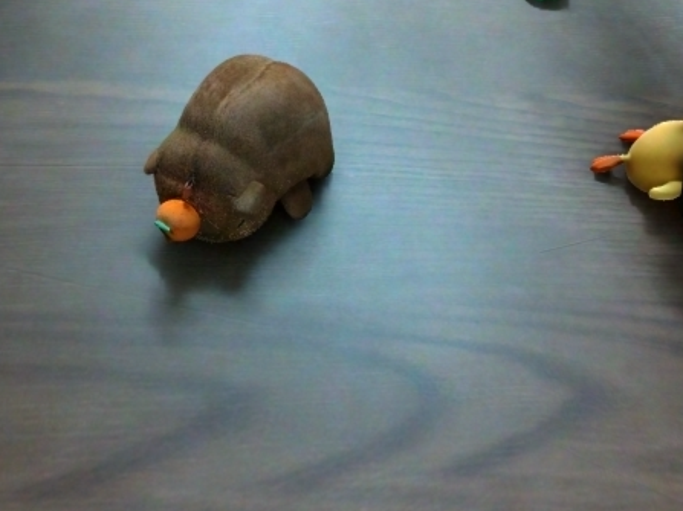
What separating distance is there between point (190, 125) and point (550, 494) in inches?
10.34

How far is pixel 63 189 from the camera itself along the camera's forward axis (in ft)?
0.950

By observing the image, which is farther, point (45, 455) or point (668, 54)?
point (668, 54)

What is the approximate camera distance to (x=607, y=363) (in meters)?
0.270

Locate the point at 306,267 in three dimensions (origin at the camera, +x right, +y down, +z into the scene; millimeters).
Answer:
(-22, 7, 280)

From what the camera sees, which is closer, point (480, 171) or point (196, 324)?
point (196, 324)

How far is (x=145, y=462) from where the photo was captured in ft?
0.714

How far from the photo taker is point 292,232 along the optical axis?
292 millimetres

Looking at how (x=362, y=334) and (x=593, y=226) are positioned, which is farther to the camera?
(x=593, y=226)

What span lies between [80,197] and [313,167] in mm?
150

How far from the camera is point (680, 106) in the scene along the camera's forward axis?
1.297 ft

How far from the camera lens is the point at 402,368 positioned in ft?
0.836

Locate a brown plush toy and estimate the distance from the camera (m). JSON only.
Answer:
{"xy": [229, 160], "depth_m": 0.236}

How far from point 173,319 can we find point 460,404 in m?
0.165

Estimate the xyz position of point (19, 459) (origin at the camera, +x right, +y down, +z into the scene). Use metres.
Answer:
(-0.152, 0.097, 0.212)

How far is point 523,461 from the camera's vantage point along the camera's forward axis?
0.778 feet

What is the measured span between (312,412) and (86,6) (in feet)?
1.250

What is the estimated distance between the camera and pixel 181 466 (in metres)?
0.219

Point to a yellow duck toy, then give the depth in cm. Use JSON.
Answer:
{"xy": [662, 170], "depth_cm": 31.5}
